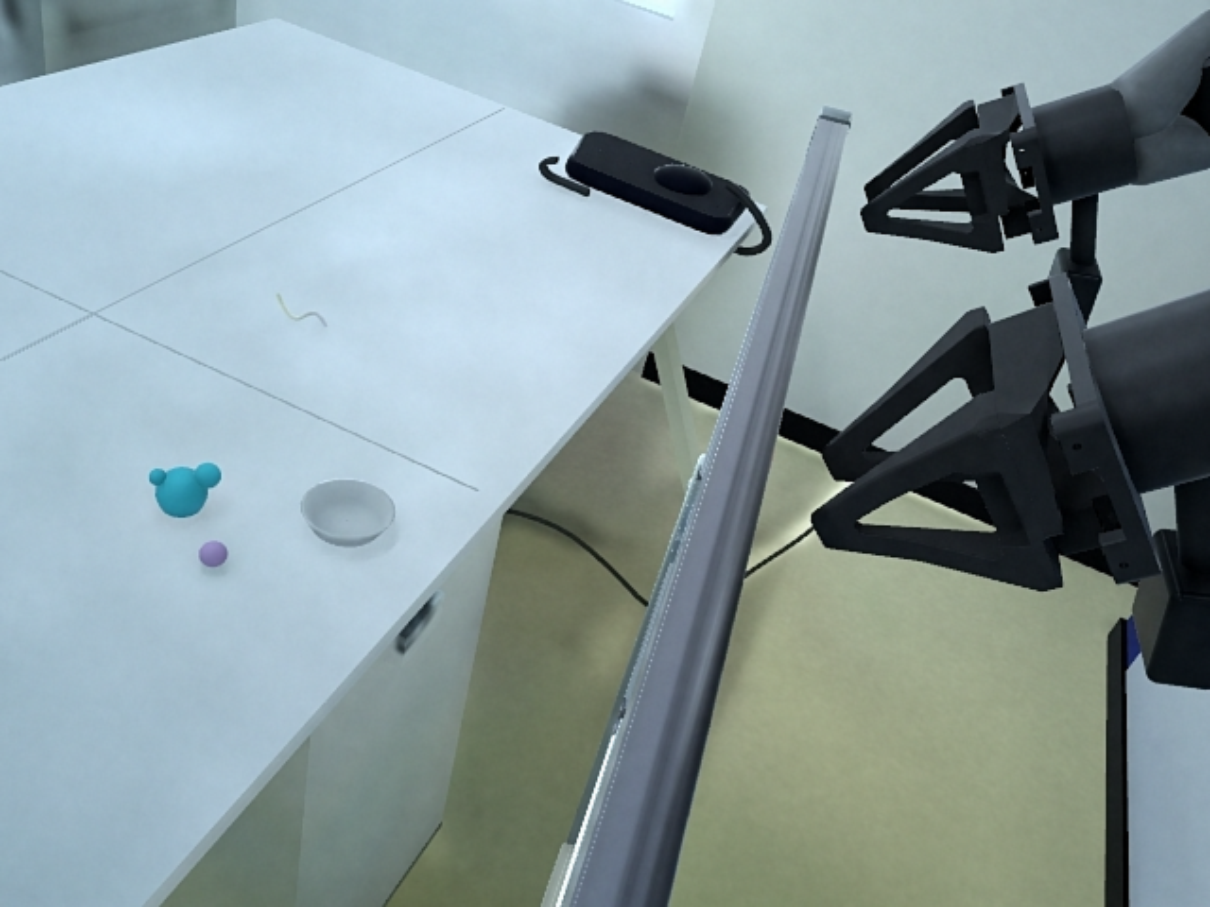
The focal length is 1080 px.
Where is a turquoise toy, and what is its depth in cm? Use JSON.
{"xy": [171, 496], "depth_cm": 110.0}
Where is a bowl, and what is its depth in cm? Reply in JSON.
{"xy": [333, 520], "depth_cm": 116.5}
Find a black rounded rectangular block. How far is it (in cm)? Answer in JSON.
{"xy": [639, 186], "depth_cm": 202.2}
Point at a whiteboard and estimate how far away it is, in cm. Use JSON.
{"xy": [672, 675], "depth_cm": 26.6}
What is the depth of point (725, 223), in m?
1.99
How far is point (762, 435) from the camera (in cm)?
35.9
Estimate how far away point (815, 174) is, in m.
0.57
